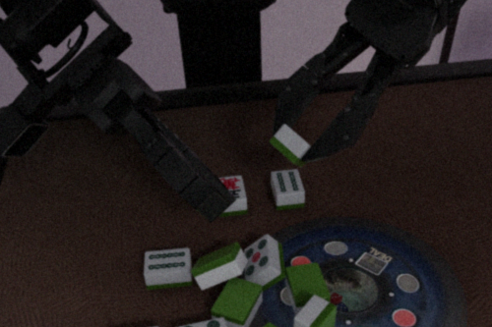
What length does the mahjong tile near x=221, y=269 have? 2.3 inches
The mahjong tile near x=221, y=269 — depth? 21.8 inches
